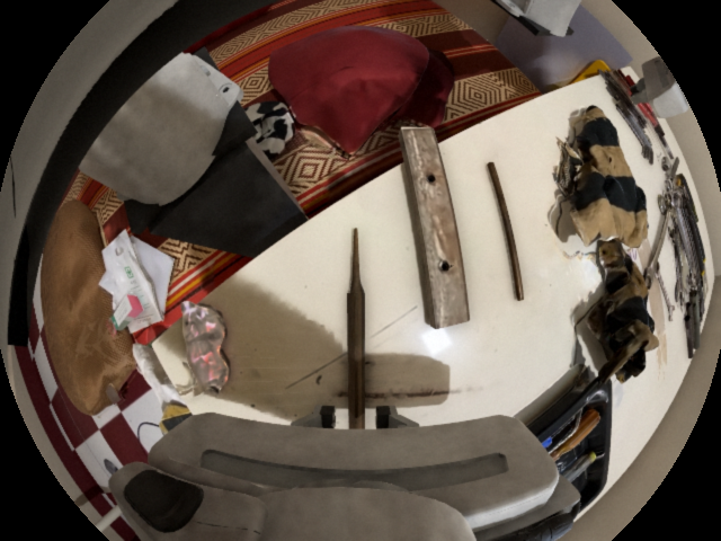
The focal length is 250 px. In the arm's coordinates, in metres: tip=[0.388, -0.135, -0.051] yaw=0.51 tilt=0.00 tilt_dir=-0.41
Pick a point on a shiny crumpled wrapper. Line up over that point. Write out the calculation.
Shiny crumpled wrapper: pixel (208, 365)
Going straight down, the gripper lands at: (355, 408)
Gap right in the image ≈ -0.128 m
Gap up in the image ≈ 0.027 m
Image right, in the arm's axes = (cos(yaw), sin(yaw)) = (cos(0.51), sin(0.51)) = (0.873, 0.488)
Image up, in the arm's axes = (-sin(yaw), cos(yaw)) = (-0.488, 0.873)
Move = gap right × image right + gap up × image up = -0.128 × (0.873, 0.488) + 0.027 × (-0.488, 0.873) = (-0.125, -0.039) m
Target = tip + move = (0.388, -0.135) + (-0.125, -0.039) = (0.263, -0.174) m
Distance to move = √((-0.125)² + (-0.039)²) = 0.131 m
Lined up to begin with (within 0.02 m)? 0.131 ≥ 0.02, so no
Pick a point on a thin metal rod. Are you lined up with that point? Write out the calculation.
Thin metal rod: pixel (491, 166)
Going straight down, the gripper lands at: (355, 408)
Gap right in the image ≈ 0.123 m
Gap up in the image ≈ 0.204 m
Image right, in the arm's axes = (cos(yaw), sin(yaw)) = (cos(0.51), sin(0.51)) = (0.873, 0.488)
Image up, in the arm's axes = (-sin(yaw), cos(yaw)) = (-0.488, 0.873)
Move = gap right × image right + gap up × image up = 0.123 × (0.873, 0.488) + 0.204 × (-0.488, 0.873) = (0.008, 0.238) m
Target = tip + move = (0.388, -0.135) + (0.008, 0.238) = (0.396, 0.103) m
Distance to move = √(0.008² + 0.238²) = 0.238 m
Lined up (within 0.02 m)? 0.238 ≥ 0.02, so no
